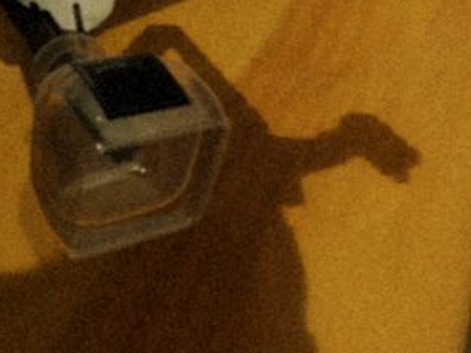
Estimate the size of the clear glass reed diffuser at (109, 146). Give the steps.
Actual span: about 6.4 cm
Opposite edges: (30, 145), (227, 149)
Apparent span = sqrt((227 - 30)^2 + (149 - 145)^2) = 197 px
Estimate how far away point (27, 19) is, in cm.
30.8
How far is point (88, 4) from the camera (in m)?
0.326
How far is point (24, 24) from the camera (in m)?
0.304
